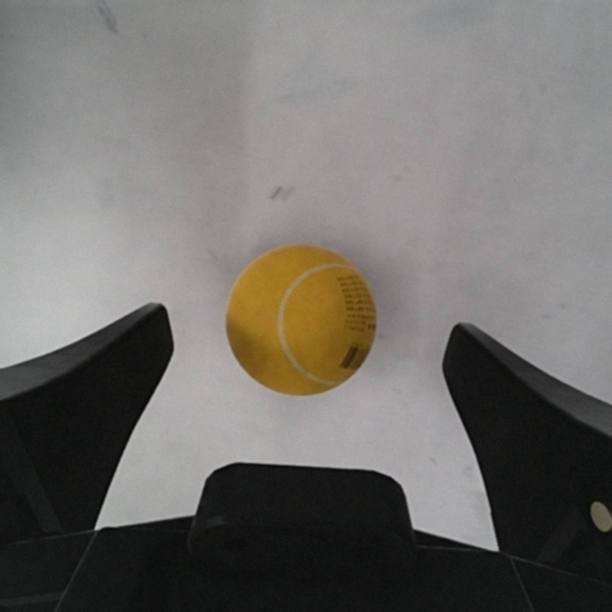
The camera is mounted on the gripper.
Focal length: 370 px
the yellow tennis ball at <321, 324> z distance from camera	12 cm
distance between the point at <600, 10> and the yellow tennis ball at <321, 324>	18 cm
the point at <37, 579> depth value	4 cm
